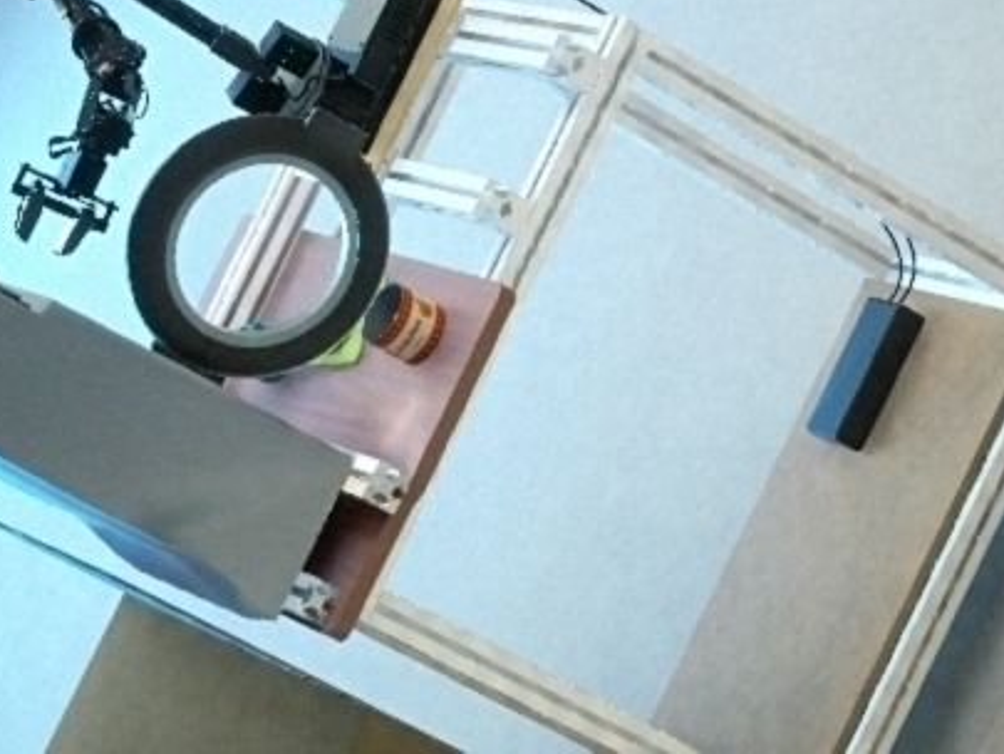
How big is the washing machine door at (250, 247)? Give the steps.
Physical size: about 25.4 cm
Edge pixels: (126, 279), (389, 213)
Size in pixels = sqrt((389 - 126)^2 + (279 - 213)^2) = 271 px
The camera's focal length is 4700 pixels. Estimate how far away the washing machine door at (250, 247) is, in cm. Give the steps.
Depth = focal length * physical size / size in pixels = 4700 * 25.4 / 271 = 440.5 cm
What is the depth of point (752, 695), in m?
4.871
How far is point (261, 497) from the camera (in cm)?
435.5
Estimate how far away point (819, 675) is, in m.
4.788
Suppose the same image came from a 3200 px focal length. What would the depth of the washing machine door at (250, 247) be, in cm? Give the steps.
Depth = focal length * physical size / size in pixels = 3200 * 25.4 / 271 = 299.9 cm
